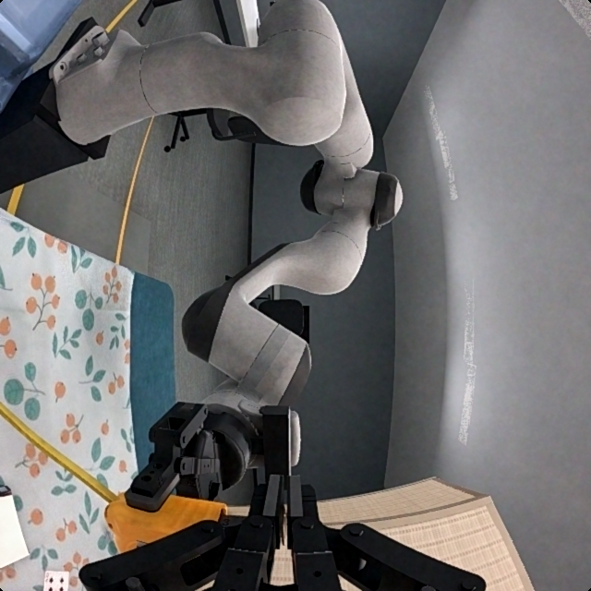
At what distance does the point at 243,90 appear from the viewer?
25.2cm

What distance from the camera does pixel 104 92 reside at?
24.5cm

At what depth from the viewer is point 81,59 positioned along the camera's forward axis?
0.22 metres

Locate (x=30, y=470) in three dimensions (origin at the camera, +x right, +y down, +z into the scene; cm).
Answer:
(-34.5, 22.8, 20.7)

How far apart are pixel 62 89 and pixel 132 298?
423mm

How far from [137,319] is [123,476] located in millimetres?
333

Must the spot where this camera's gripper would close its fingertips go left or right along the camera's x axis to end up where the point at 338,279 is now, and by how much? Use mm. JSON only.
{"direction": "right", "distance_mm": 78}

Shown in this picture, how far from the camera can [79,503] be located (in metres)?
0.28

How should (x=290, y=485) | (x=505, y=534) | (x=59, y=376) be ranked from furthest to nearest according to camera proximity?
1. (x=505, y=534)
2. (x=59, y=376)
3. (x=290, y=485)

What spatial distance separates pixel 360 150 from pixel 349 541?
519 mm

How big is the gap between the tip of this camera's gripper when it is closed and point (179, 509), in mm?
63

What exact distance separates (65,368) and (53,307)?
0.310 ft

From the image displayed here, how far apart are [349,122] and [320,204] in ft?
0.69

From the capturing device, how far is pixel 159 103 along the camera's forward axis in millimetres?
280

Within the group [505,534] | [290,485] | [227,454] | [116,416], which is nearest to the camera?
[290,485]

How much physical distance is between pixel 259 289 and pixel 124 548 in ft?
1.23

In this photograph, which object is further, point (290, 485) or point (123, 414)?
point (123, 414)

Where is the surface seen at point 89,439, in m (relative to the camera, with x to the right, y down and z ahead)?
(-0.343, 0.238, 0.347)

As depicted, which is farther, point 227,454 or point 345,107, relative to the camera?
point 345,107

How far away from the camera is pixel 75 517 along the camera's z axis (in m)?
0.25

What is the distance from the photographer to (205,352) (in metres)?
0.34

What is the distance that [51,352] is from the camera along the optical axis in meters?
0.29

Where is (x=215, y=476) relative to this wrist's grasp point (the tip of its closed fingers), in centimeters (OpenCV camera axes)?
(-6.8, 6.4, 9.8)

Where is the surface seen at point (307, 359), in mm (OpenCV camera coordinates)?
(14, 80, 352)

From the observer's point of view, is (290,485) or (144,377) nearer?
(290,485)

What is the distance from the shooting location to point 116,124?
0.30m

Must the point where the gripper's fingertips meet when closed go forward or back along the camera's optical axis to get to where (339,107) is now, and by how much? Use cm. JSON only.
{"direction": "forward", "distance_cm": 13.5}
